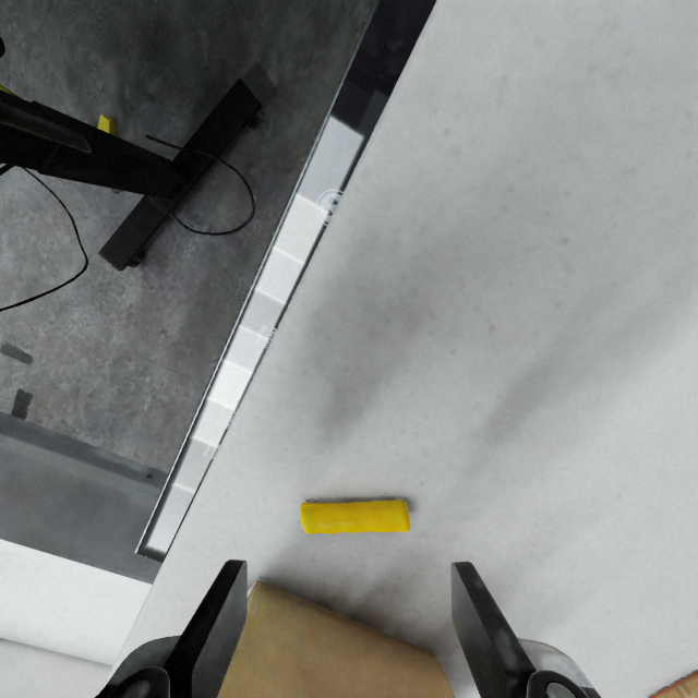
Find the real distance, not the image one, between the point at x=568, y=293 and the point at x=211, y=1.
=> approx. 111.6 cm
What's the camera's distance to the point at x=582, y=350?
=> approx. 13.2 cm
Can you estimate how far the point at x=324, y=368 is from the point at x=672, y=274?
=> approx. 14.6 cm
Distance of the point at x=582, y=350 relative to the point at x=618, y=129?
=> approx. 8.2 cm
